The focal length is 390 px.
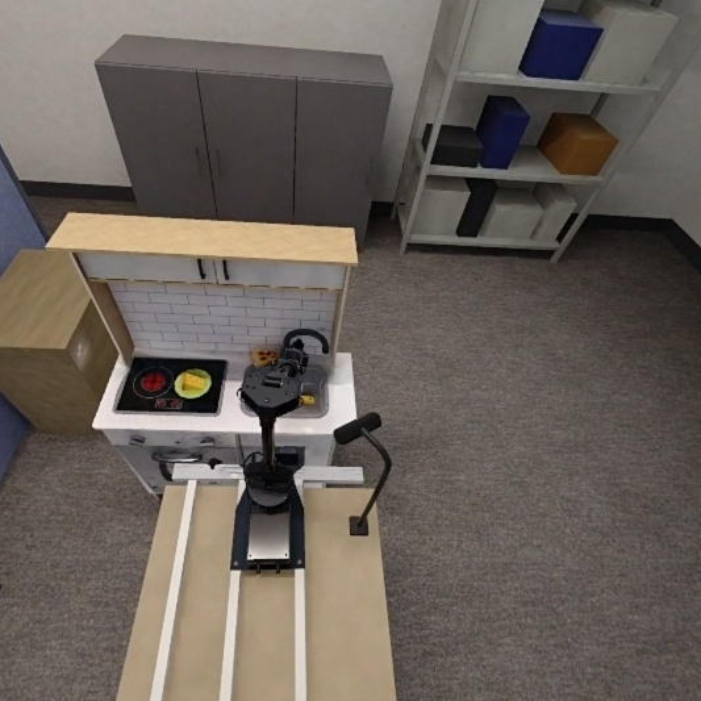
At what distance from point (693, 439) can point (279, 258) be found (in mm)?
2107

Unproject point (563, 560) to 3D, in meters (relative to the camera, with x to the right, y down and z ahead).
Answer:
(0.761, 0.766, 1.459)

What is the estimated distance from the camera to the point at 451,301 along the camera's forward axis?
91.40 inches

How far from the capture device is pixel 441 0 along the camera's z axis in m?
2.009

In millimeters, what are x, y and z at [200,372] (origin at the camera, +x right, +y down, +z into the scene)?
(-431, 67, 1082)

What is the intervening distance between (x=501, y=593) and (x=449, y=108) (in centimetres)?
242.4

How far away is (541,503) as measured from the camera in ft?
5.228

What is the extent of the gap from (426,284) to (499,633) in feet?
5.619

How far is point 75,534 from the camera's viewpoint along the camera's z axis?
1250 mm

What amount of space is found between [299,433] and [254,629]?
17.22 inches

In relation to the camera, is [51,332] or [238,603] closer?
[238,603]

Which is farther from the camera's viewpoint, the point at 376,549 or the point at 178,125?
the point at 178,125

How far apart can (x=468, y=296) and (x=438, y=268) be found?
0.275 m

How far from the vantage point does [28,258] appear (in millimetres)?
1323

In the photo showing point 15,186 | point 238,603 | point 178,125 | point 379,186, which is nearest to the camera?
point 238,603

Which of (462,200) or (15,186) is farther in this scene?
(462,200)

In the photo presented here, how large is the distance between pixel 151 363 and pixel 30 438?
84.3 cm

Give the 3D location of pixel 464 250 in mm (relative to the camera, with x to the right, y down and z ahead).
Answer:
(729, -639, 2675)

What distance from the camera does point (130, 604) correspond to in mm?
1151

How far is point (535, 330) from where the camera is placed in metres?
2.253

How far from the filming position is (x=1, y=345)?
1074 mm

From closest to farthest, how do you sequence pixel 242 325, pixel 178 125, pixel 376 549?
pixel 376 549 → pixel 242 325 → pixel 178 125

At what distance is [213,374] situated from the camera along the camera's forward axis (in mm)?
1094
